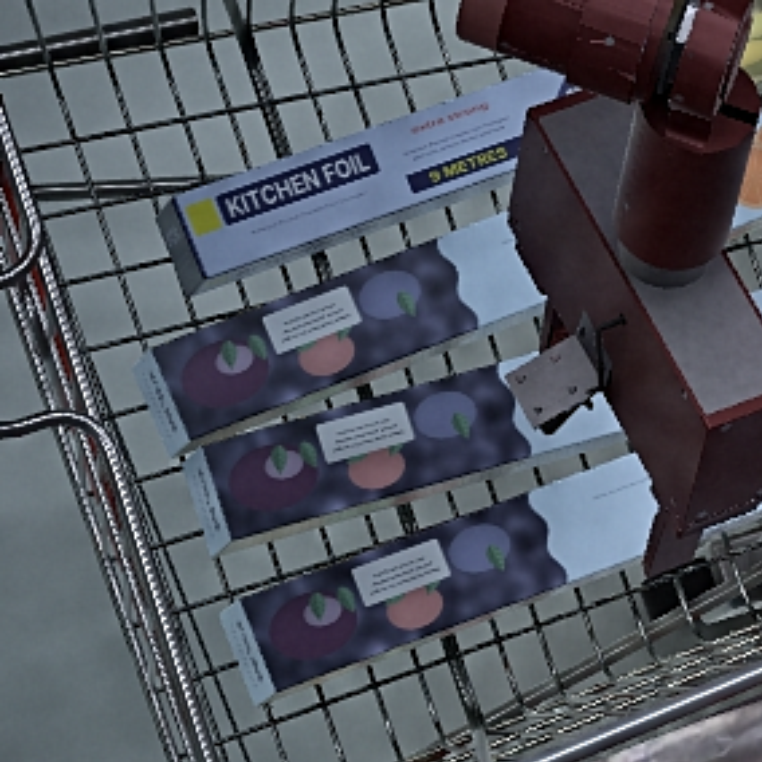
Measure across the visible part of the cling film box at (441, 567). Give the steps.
Actual size ≈ 4.5 cm
Opposite edges: (427, 529), (464, 627)
Size in the image = √((464 - 427)² + (627 - 529)²) = 105 px
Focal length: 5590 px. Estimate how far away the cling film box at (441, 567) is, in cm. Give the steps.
Distance from the camera = focal length · actual size / size in the image = 5590 · 4.5 / 105 = 239.6 cm
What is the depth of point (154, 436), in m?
2.788
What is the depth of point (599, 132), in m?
2.231
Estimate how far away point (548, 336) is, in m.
2.338
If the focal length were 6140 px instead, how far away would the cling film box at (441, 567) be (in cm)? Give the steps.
Distance from the camera = focal length · actual size / size in the image = 6140 · 4.5 / 105 = 263.1 cm
